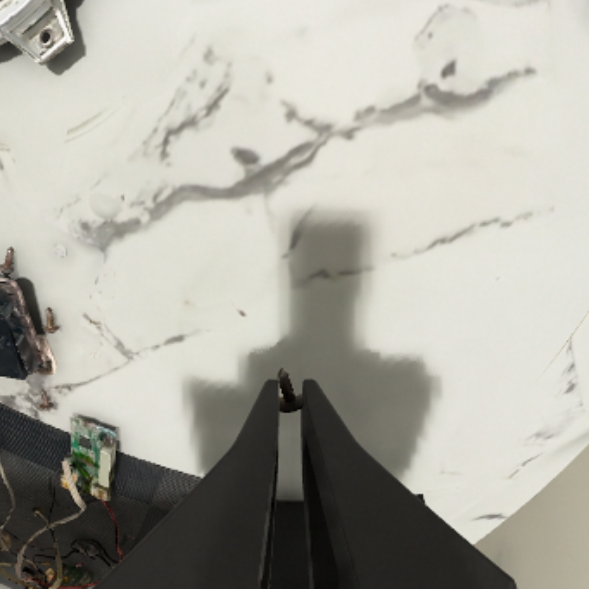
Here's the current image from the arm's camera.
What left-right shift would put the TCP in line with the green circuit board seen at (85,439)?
left 9.7 cm
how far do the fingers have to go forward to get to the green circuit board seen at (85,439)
4.1 cm
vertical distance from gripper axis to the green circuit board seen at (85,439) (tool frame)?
down 8.3 cm
